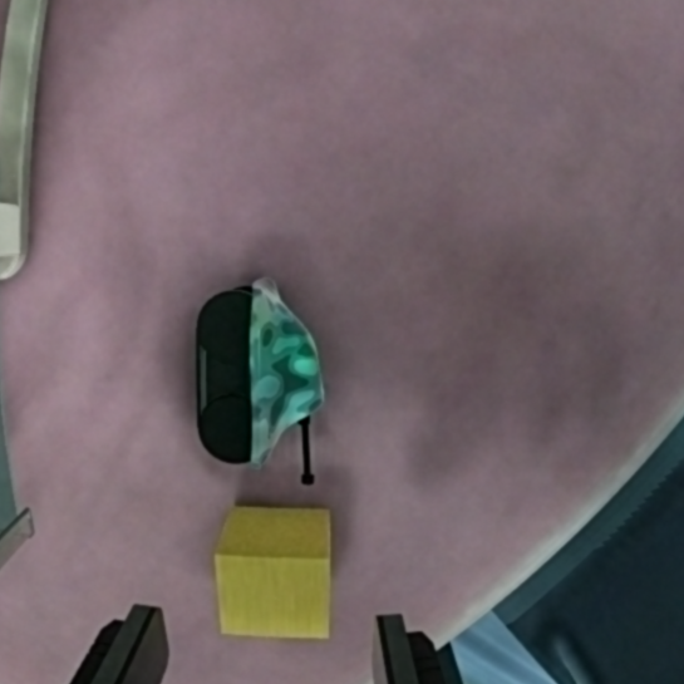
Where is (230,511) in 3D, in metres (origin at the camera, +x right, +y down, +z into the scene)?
(-0.038, 0.060, 0.181)

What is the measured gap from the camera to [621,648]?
30.4 cm

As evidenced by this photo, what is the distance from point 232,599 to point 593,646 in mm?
307

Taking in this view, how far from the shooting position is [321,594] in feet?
0.513

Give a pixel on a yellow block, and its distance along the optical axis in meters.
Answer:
(277, 575), 0.155 meters

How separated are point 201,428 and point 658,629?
33.8 cm

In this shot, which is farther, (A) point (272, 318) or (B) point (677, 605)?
(B) point (677, 605)

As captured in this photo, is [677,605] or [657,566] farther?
[657,566]

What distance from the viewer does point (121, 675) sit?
9.9 centimetres

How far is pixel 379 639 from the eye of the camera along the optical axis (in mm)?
120

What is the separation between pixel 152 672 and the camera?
0.385ft

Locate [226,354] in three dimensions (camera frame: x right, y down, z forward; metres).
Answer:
(-0.031, 0.004, 0.143)

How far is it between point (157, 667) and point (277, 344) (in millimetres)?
95

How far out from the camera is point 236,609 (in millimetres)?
157

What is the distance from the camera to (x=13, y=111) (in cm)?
15.1

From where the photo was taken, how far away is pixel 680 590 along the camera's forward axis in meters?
0.300

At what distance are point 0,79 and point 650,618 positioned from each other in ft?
1.524
